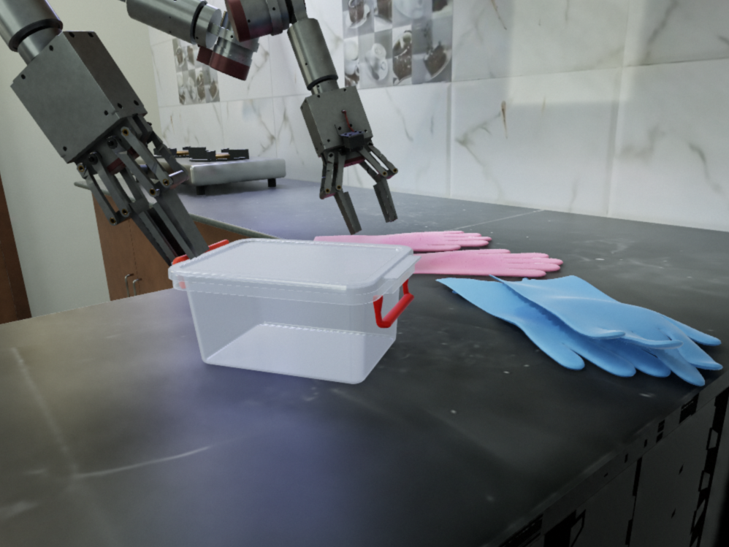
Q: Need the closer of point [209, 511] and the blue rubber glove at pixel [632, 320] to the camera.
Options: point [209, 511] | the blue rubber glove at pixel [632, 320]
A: point [209, 511]
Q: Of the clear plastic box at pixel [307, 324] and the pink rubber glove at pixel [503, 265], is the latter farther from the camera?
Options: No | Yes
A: Yes
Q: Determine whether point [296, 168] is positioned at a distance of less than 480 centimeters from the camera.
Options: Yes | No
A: Yes
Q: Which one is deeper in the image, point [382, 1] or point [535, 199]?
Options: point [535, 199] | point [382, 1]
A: point [382, 1]
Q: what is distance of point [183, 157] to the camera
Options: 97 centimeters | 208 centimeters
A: 208 centimeters
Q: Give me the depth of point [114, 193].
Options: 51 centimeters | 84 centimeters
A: 51 centimeters
